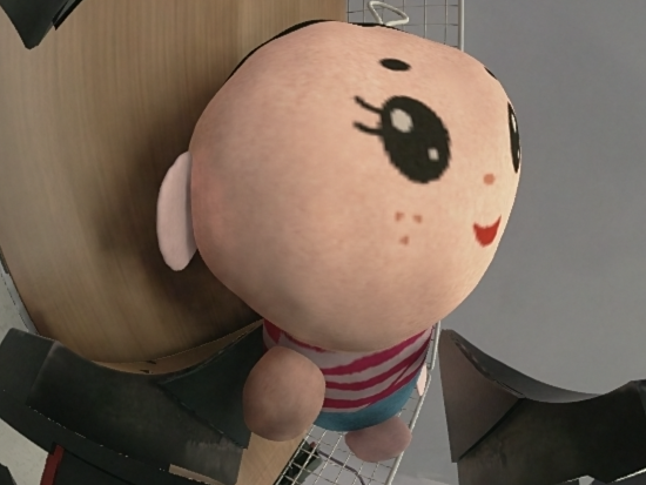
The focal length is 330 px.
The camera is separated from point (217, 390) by 3.8 inches.
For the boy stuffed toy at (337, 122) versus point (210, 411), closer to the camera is the boy stuffed toy at (337, 122).
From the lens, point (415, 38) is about 3.0 inches away.
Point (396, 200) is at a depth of 2.4 inches.
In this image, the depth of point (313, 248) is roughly 2.4 inches.
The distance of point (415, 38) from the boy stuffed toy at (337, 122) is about 1.8 inches.
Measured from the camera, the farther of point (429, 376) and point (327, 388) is point (429, 376).
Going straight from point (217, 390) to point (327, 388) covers 1.5 inches.
